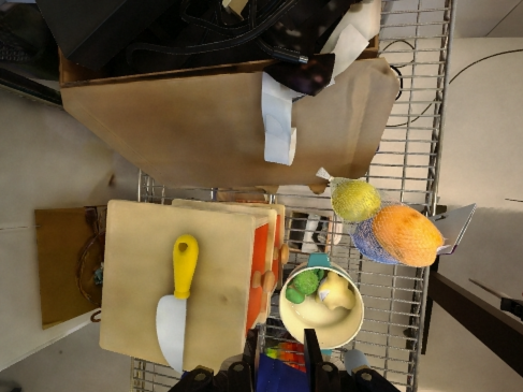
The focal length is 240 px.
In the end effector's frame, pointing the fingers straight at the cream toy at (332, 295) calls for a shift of 0.087 m to the right and 0.052 m down.
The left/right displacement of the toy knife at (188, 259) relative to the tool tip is 0.078 m to the left.
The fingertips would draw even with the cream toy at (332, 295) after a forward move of 0.209 m.
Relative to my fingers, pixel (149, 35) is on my left.
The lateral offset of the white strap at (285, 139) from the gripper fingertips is 0.005 m to the right.
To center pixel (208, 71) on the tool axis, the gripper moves 0.068 m to the left and 0.224 m up.
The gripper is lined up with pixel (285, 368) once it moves 0.013 m to the right and 0.192 m down.
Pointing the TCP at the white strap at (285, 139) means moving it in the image up.
